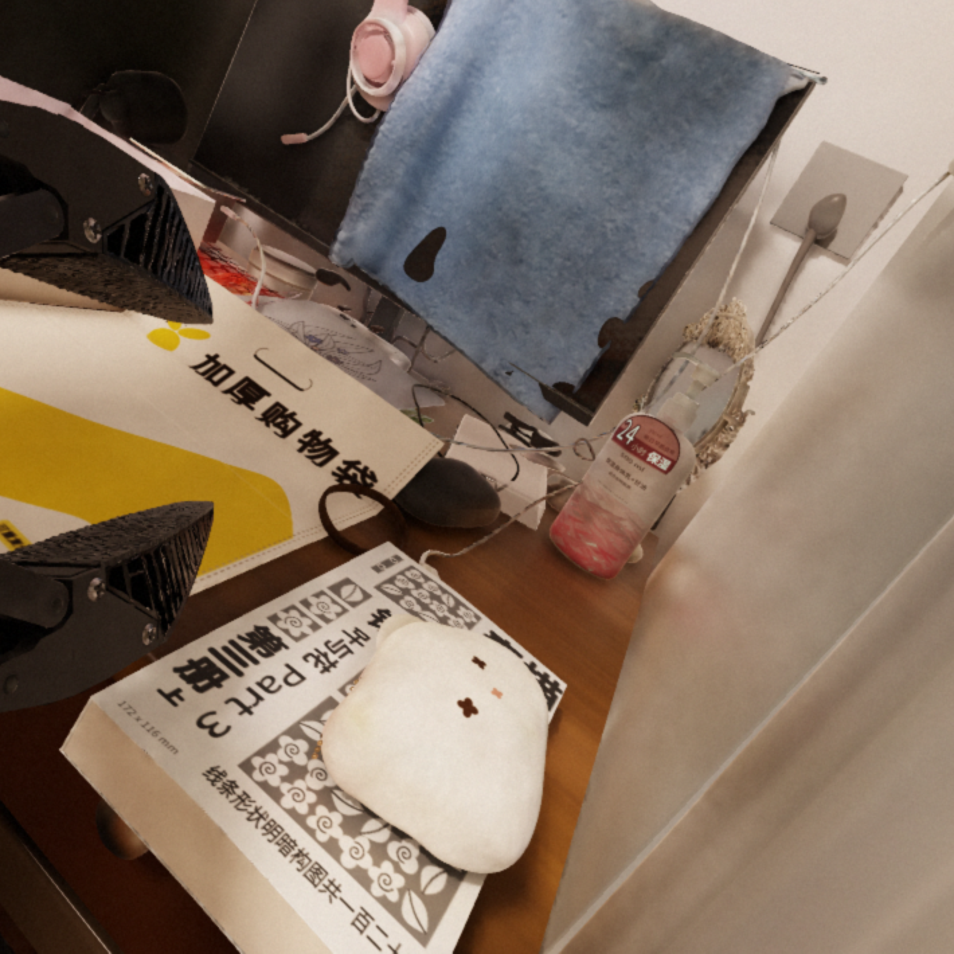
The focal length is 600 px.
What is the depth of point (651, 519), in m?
0.483
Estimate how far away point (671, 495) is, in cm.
47.9
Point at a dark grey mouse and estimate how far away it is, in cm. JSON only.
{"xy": [438, 500], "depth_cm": 42.2}
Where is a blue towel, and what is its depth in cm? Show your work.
Location: (569, 129)
Opposite edges: (417, 56), (678, 251)
Span in pixels = sqrt((678 - 417)^2 + (251 - 56)^2) = 326 px
True span ≈ 30.4 cm
Depth = focal length * true span / span in pixels = 600 * 30.4 / 326 = 56.0 cm
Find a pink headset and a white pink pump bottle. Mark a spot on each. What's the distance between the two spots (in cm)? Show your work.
Pink headset: pixel (388, 20), depth ≈ 56.9 cm
White pink pump bottle: pixel (595, 535), depth ≈ 48.6 cm
Offset across the image ≈ 50.3 cm
Depth offset = 56.9 - 48.6 = 8.3 cm
Distance = sqrt(offset across the image^2 + depth offset^2) = sqrt(50.3^2 + 8.3^2) = 51.0 cm
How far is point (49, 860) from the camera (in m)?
0.299
